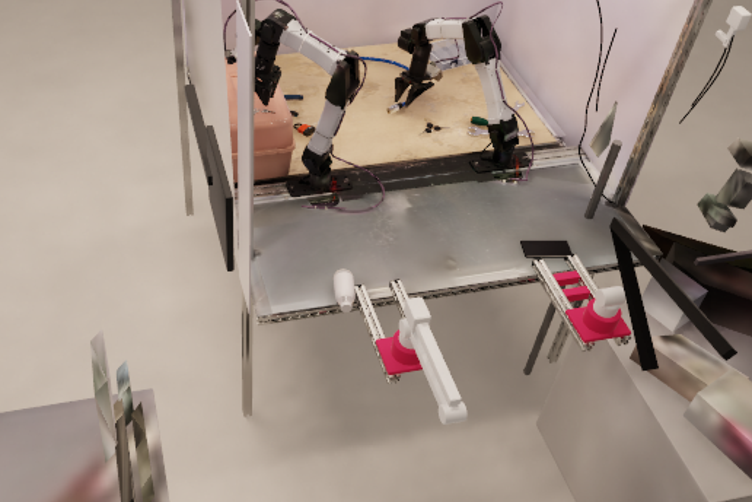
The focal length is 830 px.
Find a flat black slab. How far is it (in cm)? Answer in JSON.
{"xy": [561, 253], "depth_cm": 240.4}
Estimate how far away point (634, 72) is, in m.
2.446
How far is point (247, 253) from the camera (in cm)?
218.5
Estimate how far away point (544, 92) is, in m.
2.965
